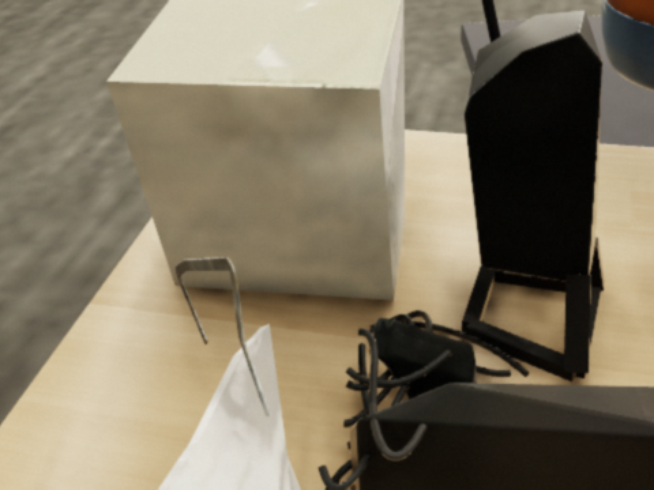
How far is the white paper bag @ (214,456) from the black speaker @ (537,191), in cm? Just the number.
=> 20.9
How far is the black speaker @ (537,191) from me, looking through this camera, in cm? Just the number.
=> 46.4
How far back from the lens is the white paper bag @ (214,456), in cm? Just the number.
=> 35.0
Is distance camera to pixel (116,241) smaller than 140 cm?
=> No
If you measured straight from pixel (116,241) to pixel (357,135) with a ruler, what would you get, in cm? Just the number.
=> 199.0
